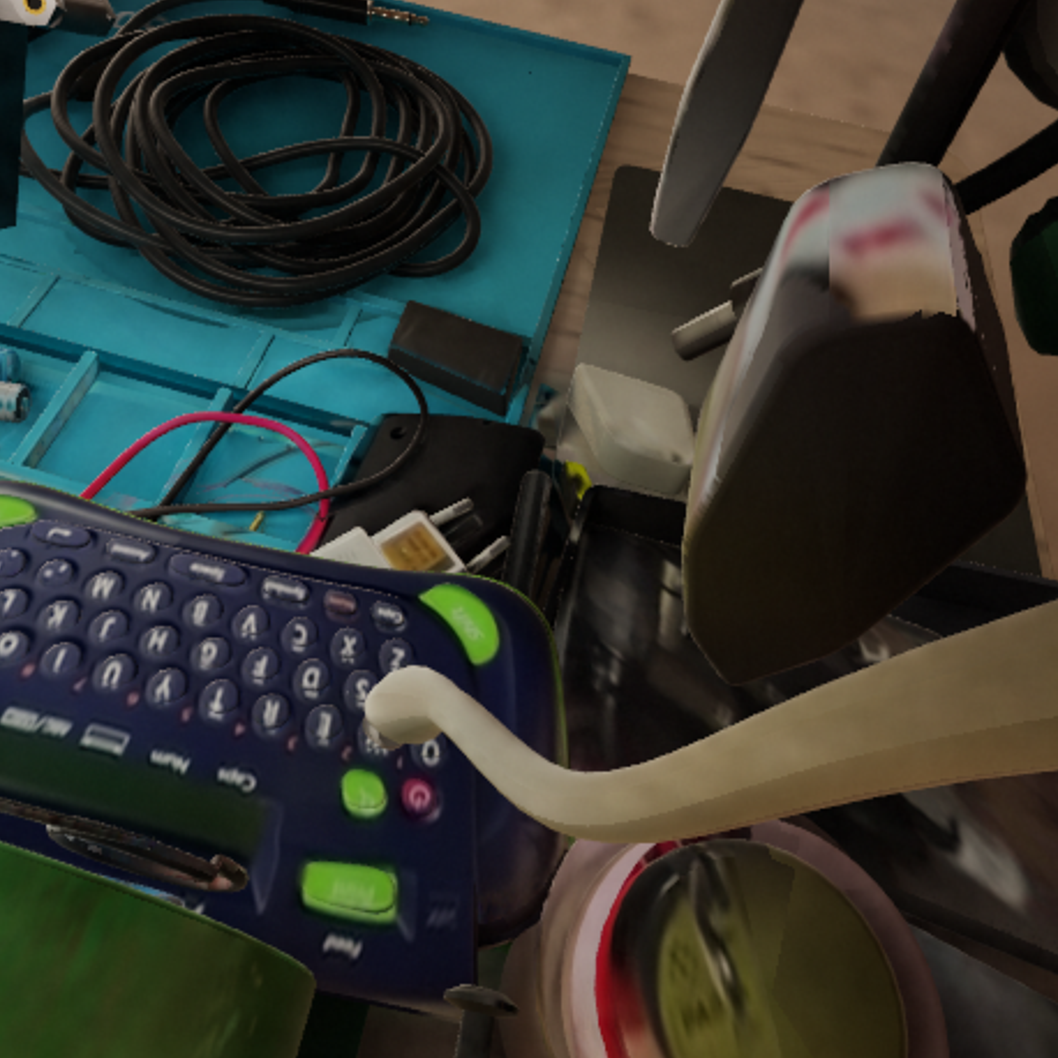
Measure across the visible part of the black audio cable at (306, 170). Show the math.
Actual span: about 17.2 cm
Opposite edges: (55, 126), (475, 201)
Apparent span = sqrt((475 - 55)^2 + (201 - 126)^2) = 427 px
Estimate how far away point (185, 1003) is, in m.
0.078
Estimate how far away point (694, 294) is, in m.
0.378
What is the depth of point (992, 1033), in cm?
17.2
